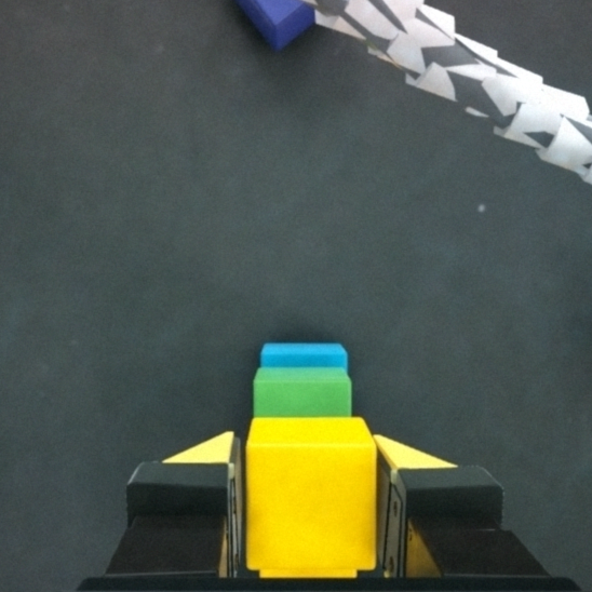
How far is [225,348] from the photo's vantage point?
0.282 metres

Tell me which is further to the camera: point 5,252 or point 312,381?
point 5,252

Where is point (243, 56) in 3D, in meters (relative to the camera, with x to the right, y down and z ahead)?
(-0.020, -0.091, 0.279)

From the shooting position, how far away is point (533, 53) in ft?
0.919

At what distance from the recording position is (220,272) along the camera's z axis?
281 millimetres

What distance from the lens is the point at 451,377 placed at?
11.16 inches

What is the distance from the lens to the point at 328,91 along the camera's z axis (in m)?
0.280

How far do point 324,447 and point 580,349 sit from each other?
0.515ft

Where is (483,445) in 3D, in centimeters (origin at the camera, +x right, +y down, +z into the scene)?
(7.3, 5.9, 28.4)

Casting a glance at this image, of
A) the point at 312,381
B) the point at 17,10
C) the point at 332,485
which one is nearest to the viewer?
the point at 332,485

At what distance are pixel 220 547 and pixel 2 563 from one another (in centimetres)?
20.2

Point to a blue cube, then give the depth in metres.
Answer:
(333, 353), 0.253 metres

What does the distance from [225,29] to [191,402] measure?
0.144m

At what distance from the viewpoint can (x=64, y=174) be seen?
28.0cm

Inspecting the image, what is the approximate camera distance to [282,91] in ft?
0.917

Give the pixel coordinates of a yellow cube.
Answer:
[317,512]

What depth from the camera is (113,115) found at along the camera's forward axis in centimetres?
27.9

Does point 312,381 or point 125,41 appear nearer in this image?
point 312,381

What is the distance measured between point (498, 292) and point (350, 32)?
0.225 m
